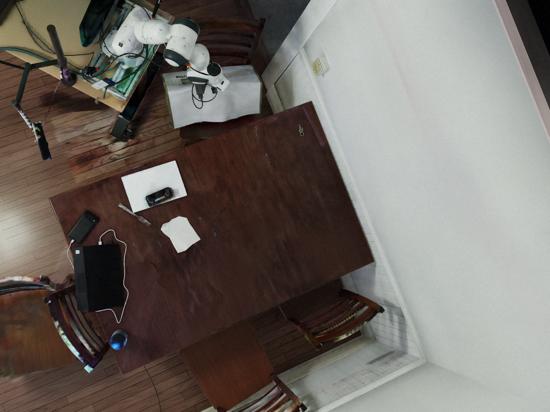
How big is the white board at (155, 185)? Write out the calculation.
Physical size ≈ 29.9 cm
Edge pixels: (127, 195), (181, 177)
Size in pixels = √((181 - 127)² + (195 - 177)²) = 57 px
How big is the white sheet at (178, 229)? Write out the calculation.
Physical size ≈ 17.5 cm
Edge pixels: (171, 219), (190, 246)
Size in pixels = √((190 - 171)² + (246 - 219)²) = 33 px
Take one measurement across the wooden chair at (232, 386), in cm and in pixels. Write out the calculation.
Physical size ≈ 42.0 cm
Edge pixels: (209, 401), (270, 362)
Size in pixels = √((270 - 209)² + (401 - 362)²) = 72 px
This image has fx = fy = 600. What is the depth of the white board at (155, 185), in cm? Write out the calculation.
Depth = focal length · physical size / size in pixels = 600 · 29.9 / 57 = 314.7 cm
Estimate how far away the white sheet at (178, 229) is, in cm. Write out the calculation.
Depth = focal length · physical size / size in pixels = 600 · 17.5 / 33 = 318.2 cm
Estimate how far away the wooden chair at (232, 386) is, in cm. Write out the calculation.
Depth = focal length · physical size / size in pixels = 600 · 42.0 / 72 = 350.0 cm
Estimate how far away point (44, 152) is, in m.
2.662
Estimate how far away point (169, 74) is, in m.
3.479
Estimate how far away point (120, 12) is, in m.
3.250
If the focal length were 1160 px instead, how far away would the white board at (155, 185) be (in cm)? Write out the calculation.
Depth = focal length · physical size / size in pixels = 1160 · 29.9 / 57 = 608.5 cm
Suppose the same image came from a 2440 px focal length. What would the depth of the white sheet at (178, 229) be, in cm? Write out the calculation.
Depth = focal length · physical size / size in pixels = 2440 · 17.5 / 33 = 1293.9 cm
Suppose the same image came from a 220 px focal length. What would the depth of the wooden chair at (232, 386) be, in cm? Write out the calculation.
Depth = focal length · physical size / size in pixels = 220 · 42.0 / 72 = 128.3 cm
